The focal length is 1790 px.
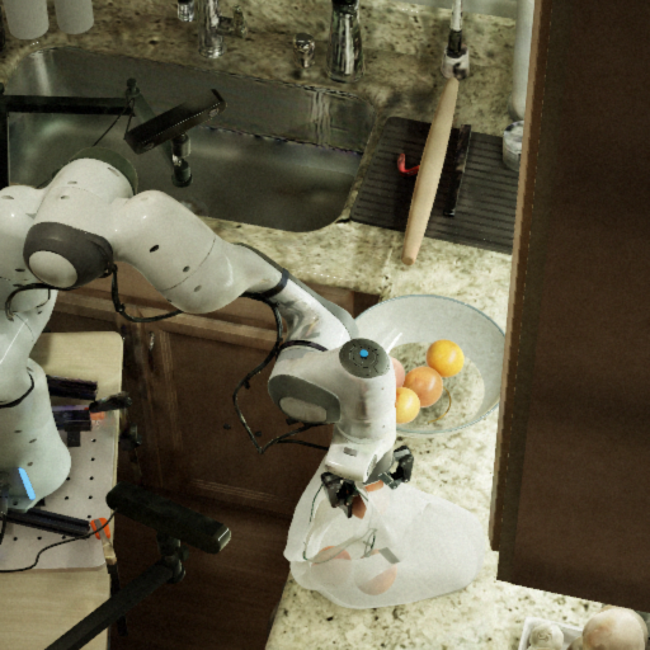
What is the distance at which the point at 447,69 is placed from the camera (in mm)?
3480

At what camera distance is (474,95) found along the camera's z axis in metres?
3.466

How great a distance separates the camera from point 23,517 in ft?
9.301

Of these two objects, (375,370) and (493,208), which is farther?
(493,208)

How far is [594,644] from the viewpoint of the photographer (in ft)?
8.062

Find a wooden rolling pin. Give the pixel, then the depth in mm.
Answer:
[434,147], 3287 mm

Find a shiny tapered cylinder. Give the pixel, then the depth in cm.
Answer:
(348, 61), 346.0 cm

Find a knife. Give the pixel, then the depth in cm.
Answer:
(456, 174), 327.9 cm

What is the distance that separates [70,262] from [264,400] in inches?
48.65

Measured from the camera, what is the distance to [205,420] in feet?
11.901

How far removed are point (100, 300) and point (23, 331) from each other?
2.668 ft

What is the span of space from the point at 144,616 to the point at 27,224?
1.543 m

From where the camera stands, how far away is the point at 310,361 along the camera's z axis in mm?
2486

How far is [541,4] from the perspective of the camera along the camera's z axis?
154.5cm

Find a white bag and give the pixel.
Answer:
[408,568]

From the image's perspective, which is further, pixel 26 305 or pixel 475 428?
pixel 475 428

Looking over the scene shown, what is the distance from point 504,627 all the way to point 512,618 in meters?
0.020

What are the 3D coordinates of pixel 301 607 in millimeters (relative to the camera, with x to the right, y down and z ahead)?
(-35, 426, 2702)

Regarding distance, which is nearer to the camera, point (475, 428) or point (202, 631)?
point (475, 428)

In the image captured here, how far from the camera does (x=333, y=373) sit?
246.0 centimetres

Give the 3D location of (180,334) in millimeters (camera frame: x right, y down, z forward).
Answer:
(-276, 18, 3436)
